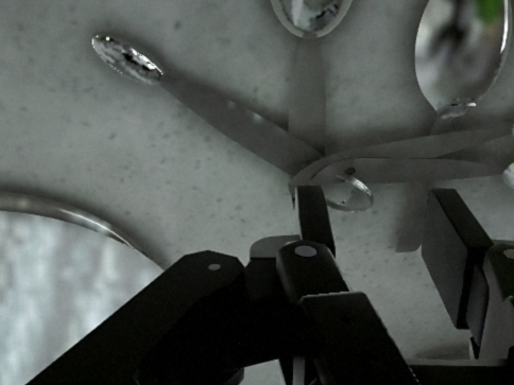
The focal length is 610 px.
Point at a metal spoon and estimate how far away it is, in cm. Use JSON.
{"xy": [464, 4], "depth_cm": 19.5}
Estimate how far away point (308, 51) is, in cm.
21.6
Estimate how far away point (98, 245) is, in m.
0.28
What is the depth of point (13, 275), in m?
0.25
